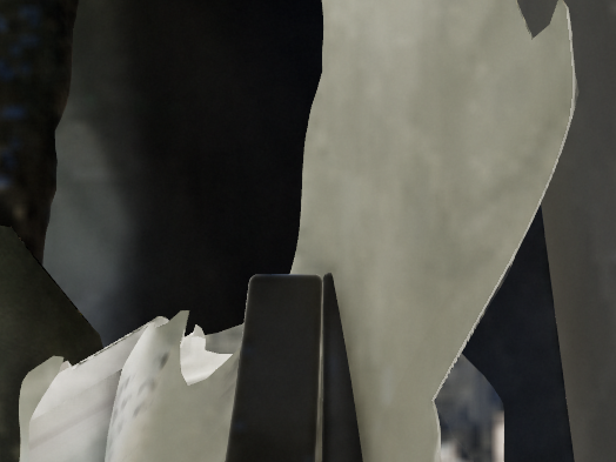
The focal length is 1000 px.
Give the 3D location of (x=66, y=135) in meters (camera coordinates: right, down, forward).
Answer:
(-0.100, -0.039, 0.416)

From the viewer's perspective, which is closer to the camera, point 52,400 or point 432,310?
point 432,310

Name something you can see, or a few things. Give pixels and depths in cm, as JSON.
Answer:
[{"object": "white tissue", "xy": [395, 183], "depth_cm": 8.0}]

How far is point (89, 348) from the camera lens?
0.29m

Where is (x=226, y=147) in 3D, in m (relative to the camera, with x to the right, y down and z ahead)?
(-0.033, -0.034, 0.408)

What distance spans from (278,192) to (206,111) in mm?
50

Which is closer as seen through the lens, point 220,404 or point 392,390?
point 392,390

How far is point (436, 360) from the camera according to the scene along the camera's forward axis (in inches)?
2.61

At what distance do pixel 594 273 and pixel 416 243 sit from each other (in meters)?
0.26

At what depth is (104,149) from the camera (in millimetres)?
412

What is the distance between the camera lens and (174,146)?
1.346ft

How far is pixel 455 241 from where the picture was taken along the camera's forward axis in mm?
69

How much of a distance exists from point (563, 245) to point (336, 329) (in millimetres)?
297

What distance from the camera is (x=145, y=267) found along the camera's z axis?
385 millimetres

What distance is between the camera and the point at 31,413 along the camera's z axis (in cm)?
14.2

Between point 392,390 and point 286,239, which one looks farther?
point 286,239

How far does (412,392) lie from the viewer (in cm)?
6.8
